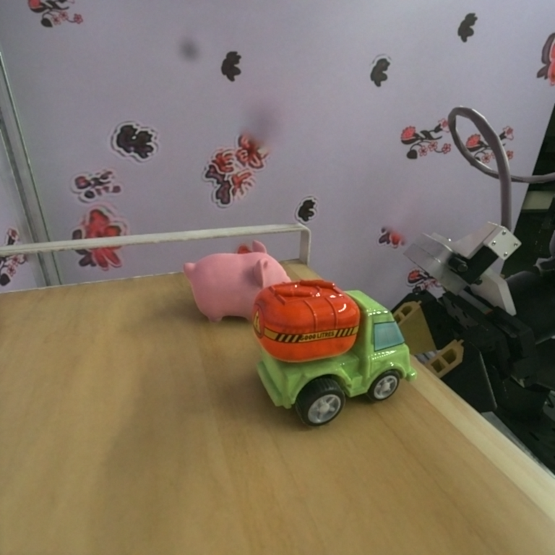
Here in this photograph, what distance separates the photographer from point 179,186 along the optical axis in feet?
2.000

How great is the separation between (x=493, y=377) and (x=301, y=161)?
1.636 feet

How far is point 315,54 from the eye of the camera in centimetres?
56.3

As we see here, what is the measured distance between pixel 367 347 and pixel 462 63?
73.4cm

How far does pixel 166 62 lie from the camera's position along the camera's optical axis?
53.1cm

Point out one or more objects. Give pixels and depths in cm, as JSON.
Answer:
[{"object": "toy truck", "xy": [300, 322], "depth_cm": 8.5}, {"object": "pink plastic toy pig", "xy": [223, 279], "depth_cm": 13.7}]

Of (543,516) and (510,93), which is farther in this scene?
(510,93)

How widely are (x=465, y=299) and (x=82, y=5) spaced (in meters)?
0.645

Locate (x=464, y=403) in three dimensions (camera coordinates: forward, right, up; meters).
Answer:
(0.105, 0.059, -0.040)

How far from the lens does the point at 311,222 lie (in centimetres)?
68.4

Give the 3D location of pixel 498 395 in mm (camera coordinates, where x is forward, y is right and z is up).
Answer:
(255, 171, -91)

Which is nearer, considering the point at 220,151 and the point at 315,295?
the point at 315,295

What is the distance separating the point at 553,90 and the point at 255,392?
0.893 m

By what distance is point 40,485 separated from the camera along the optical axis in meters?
0.078

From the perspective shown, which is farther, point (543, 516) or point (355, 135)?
point (355, 135)

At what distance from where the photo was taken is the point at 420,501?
7.7 centimetres

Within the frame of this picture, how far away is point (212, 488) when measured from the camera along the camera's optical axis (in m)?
0.079

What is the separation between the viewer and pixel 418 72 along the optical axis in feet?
1.982
